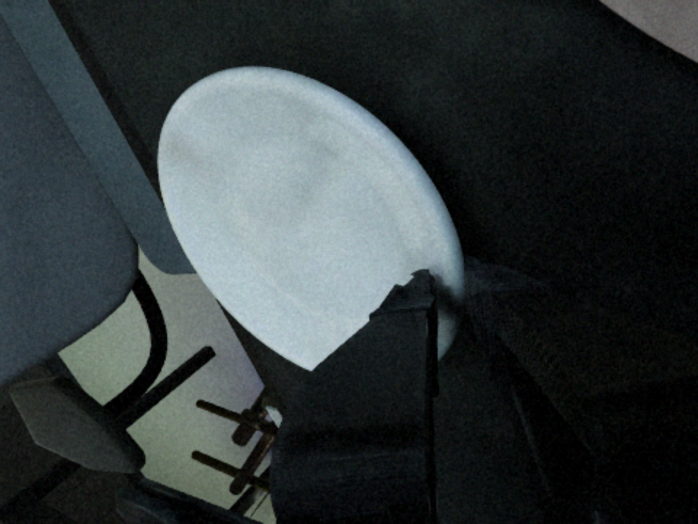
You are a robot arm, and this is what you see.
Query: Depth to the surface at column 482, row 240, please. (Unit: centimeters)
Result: By my estimate, the surface at column 482, row 240 is 16.5 cm from the camera.
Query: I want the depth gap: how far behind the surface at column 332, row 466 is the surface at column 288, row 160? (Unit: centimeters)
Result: Measured from the camera, the surface at column 288, row 160 sits behind the surface at column 332, row 466 by 8.6 cm.
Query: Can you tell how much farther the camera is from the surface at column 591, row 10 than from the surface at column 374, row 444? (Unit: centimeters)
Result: Taking the surface at column 374, row 444 as the reference, the surface at column 591, row 10 is farther away by 4.5 cm.
